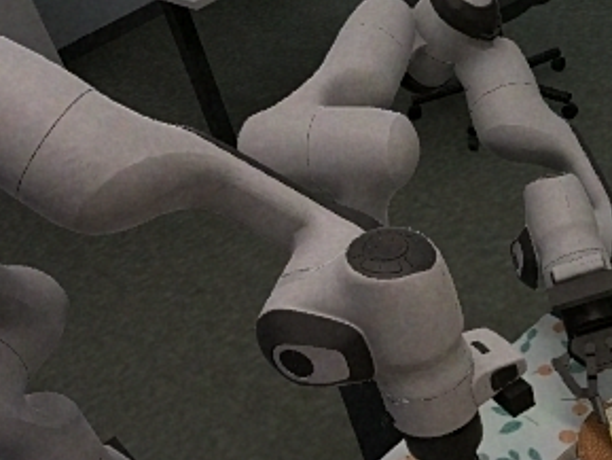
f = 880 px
Q: What's the z-distance of the point at <361, 425> from the camera? Reply in plain English.
A: Its depth is about 1.491 m.
Q: distance camera the point at <32, 168>
Reply in plain English.
A: Close to 0.706 m.
Q: I'm checking: the point at <610, 282> further than 0.7 m from the camera? Answer yes or no.
A: yes
Q: What is the depth value of the point at <579, 145>? Reply in plain English.
A: The point at <579, 145> sits about 1.293 m away.
Q: I'd like the distance from the camera to the point at <574, 259>. Reply in plain English.
A: Its depth is about 1.088 m.
Q: Is the point at <356, 71> farther from the camera than the point at <318, 314>, or is it the other way around? Reply in plain English.
A: The point at <356, 71> is further away.
